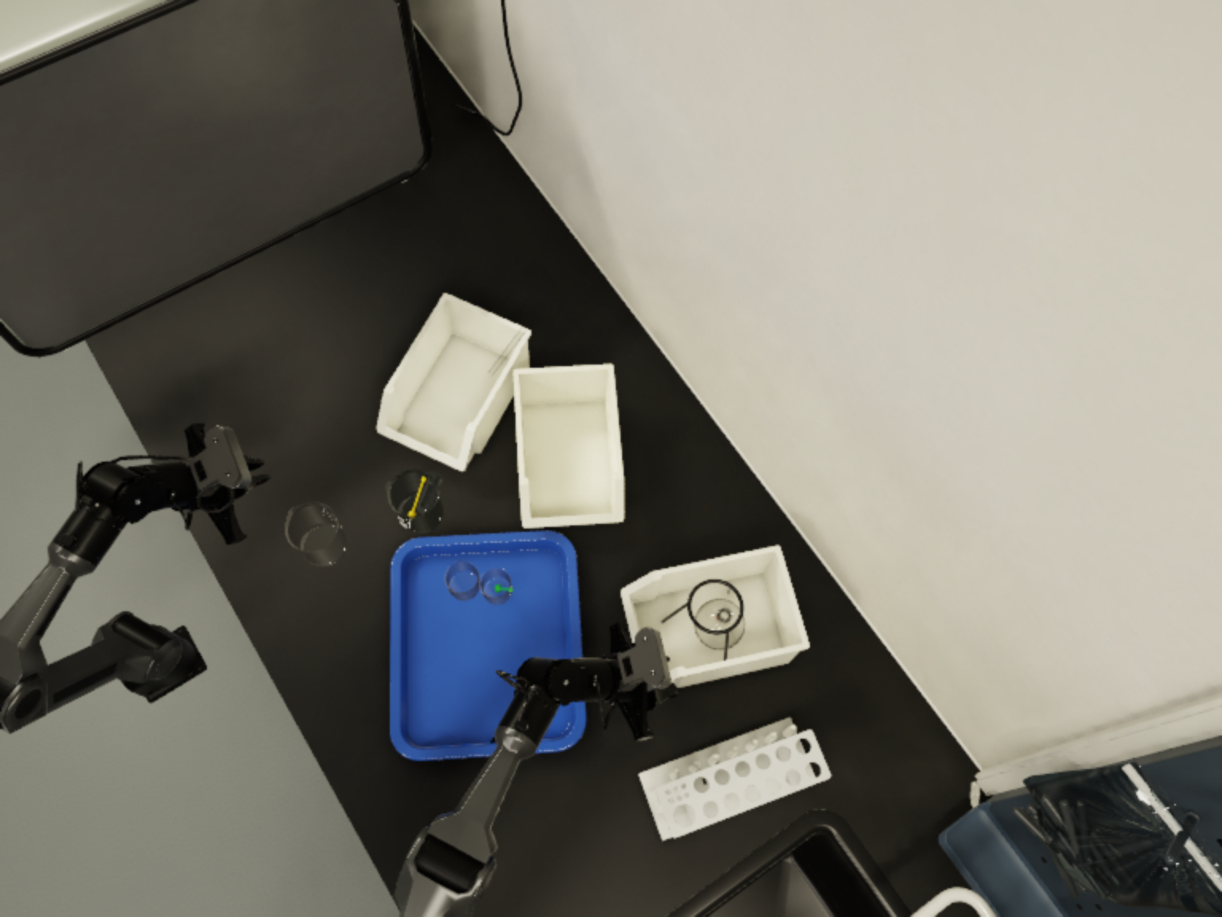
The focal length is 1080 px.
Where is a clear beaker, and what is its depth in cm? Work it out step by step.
Pixel: (320, 527)
Opposite edges: (291, 546), (339, 523)
Apparent size = sqrt((339 - 291)^2 + (546 - 523)^2) = 53 px
Actual size ≈ 7.6 cm
Distance = focal length * actual size / apparent size = 1080 * 7.6 / 53 = 154.9 cm
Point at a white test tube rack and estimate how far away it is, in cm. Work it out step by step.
Pixel: (667, 787)
Opposite edges: (651, 808), (818, 745)
Apparent size = sqrt((818 - 651)^2 + (808 - 745)^2) = 178 px
Actual size ≈ 25.6 cm
Distance = focal length * actual size / apparent size = 1080 * 25.6 / 178 = 155.3 cm
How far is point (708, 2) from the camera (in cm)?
117.1
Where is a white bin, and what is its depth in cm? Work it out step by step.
Pixel: (549, 427)
Opposite edges: (565, 366), (573, 525)
Apparent size = sqrt((573 - 565)^2 + (525 - 366)^2) = 159 px
Actual size ≈ 24.9 cm
Distance = focal length * actual size / apparent size = 1080 * 24.9 / 159 = 169.1 cm
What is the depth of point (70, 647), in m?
2.360
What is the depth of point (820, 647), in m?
1.666
